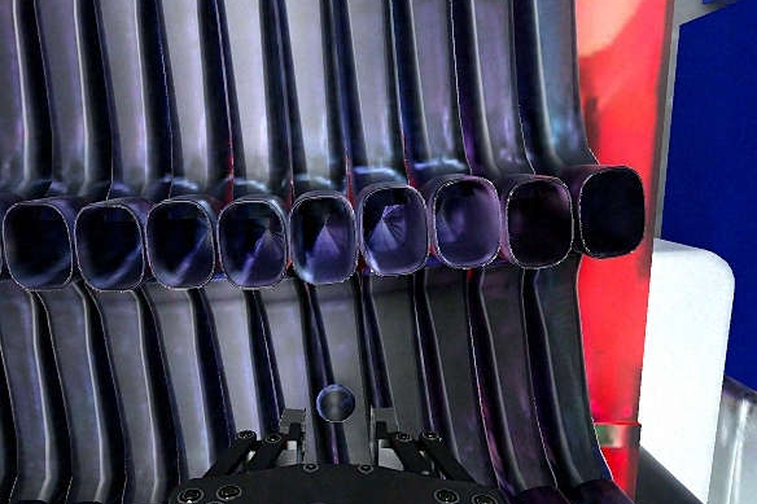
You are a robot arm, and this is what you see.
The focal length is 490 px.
Which way must you shift to be aligned with pixel (x=233, y=355): left or right?
left

Work out how far left or right the small round cap located at (x=328, y=400) is from the claw. I need it in m. Count left as positive.
0.004

Which way is pixel (x=217, y=80) from the fingertips, left or right, and how far? I need it in m. Count left as positive.
0.050

how far forward must the claw go to be level with pixel (x=217, y=80)
I need it in m.
0.016

Along the gripper's own up/down axis, how far is the small round cap located at (x=328, y=400) from the gripper's pointing line? I need it in m. Count up as positive.
0.004

Determine, in the wrist camera frame, whether the TCP must shift up or down to point straight at pixel (x=217, y=80).
up

The distance from the gripper fingertips to pixel (x=306, y=259) is what? I need it in m.
0.070

